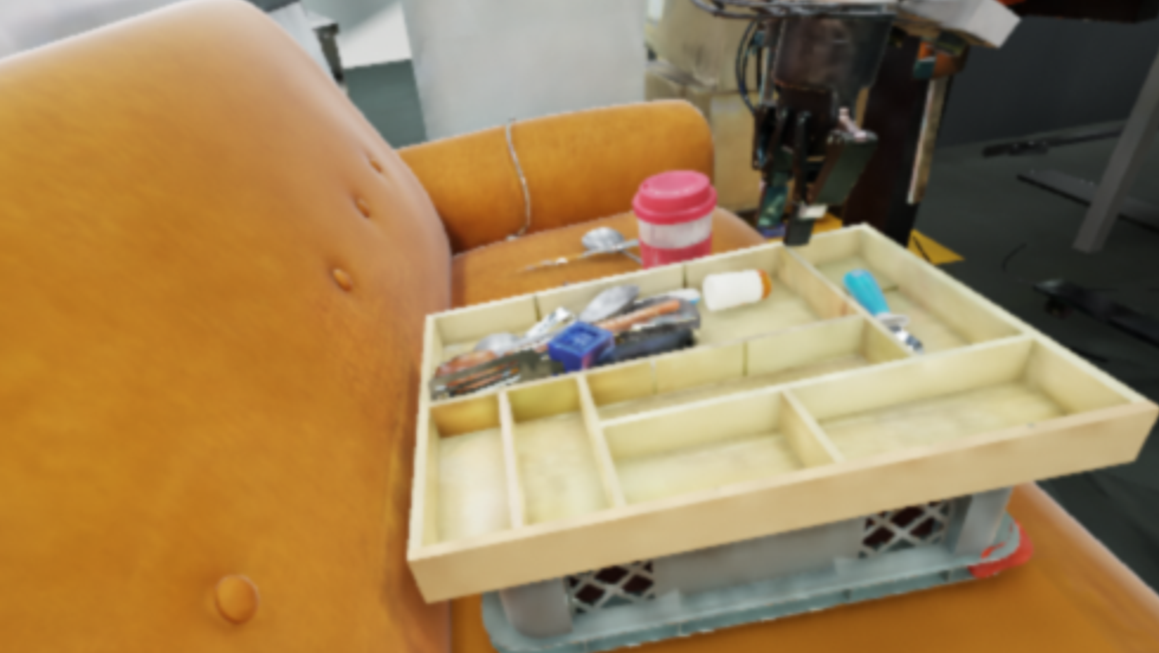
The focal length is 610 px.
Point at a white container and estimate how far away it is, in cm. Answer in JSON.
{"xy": [727, 289], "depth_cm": 56.0}
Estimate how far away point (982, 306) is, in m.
0.456
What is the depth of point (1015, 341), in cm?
41.7
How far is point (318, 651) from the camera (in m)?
0.300
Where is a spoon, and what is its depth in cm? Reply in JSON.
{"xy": [606, 299], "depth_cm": 58.4}
